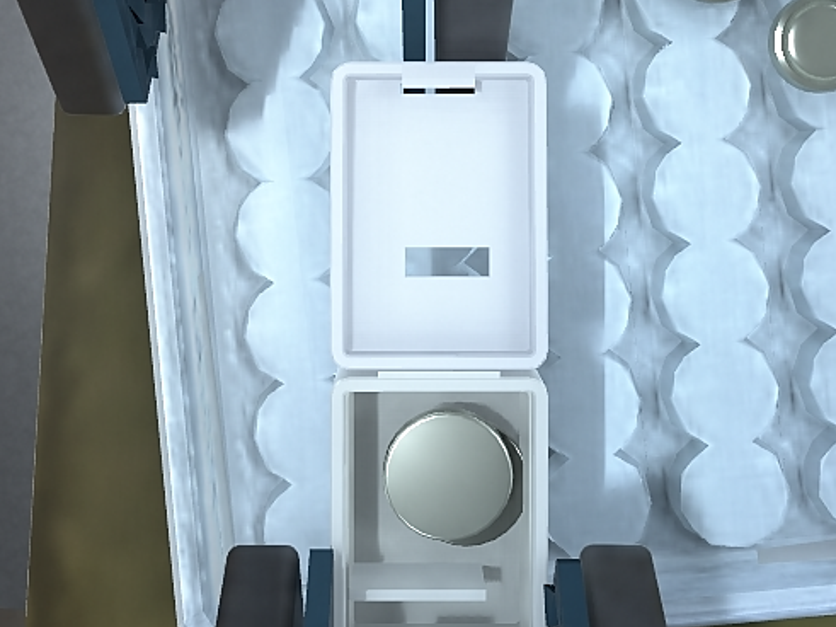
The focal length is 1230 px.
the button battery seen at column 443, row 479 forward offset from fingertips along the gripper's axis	0.2 inches
